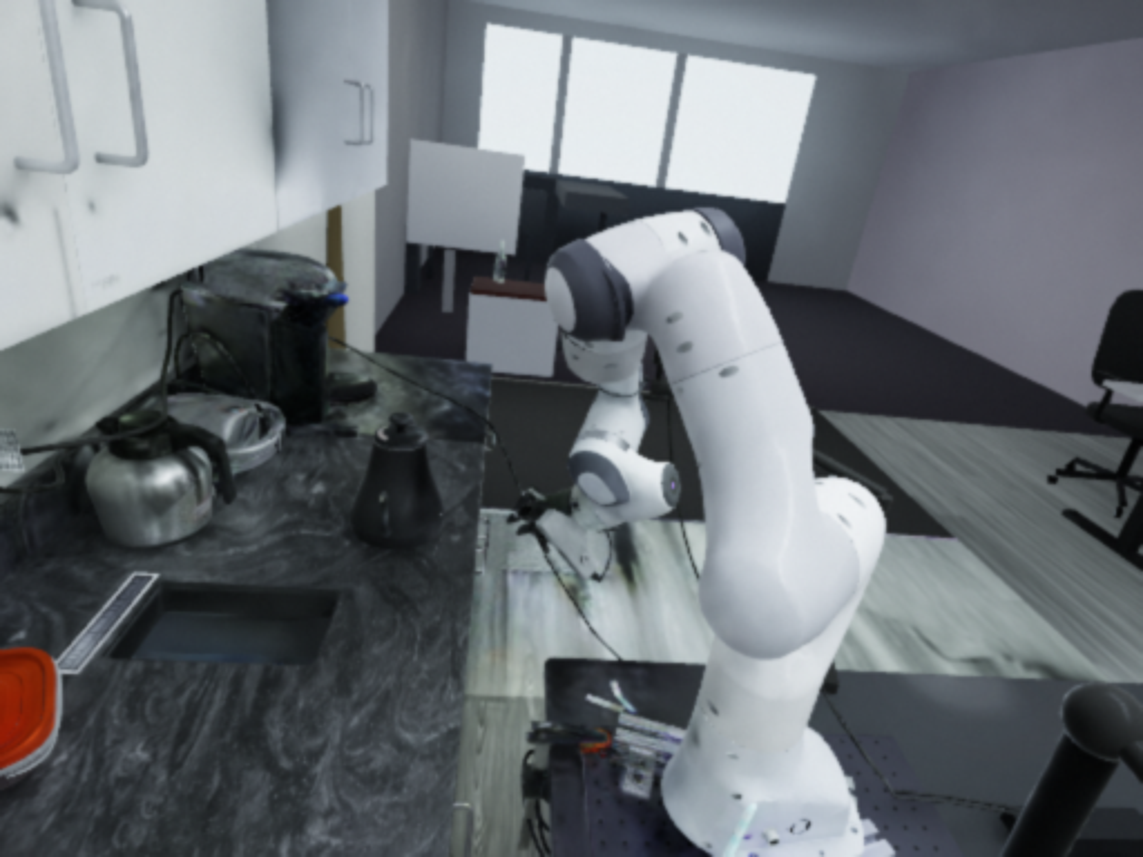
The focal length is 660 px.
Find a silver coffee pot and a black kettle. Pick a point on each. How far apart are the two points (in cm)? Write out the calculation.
Silver coffee pot: at (177, 474), depth ≈ 93.5 cm
Black kettle: at (409, 521), depth ≈ 101.4 cm
Gap in the image plane ≈ 31.8 cm
Depth gap = 101.4 − 93.5 = 7.9 cm
Total distance = √(gap in the image plane² + depth gap²) = √(31.8² + 7.9²) = 32.8 cm
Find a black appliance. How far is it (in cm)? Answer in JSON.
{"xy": [284, 286], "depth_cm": 128.4}
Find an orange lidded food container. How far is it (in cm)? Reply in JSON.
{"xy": [12, 777], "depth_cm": 60.7}
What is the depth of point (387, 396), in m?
1.578
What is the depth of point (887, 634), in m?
2.370
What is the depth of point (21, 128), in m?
0.398
